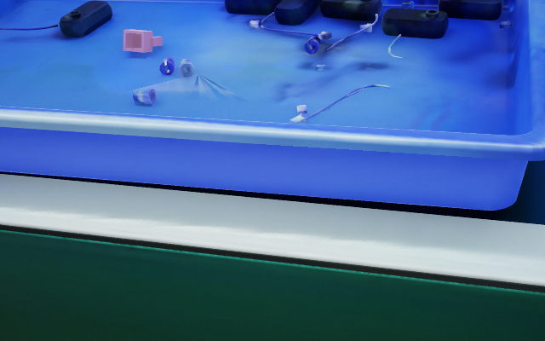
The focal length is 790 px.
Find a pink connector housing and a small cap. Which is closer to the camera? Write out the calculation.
Pink connector housing: pixel (133, 41), depth ≈ 56.3 cm
Small cap: pixel (137, 95), depth ≈ 49.1 cm
Depths: 49.1 < 56.3
Answer: small cap
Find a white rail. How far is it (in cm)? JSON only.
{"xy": [341, 232], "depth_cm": 37.3}
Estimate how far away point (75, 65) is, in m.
0.553
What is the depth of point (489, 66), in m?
0.501
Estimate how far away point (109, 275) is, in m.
0.366
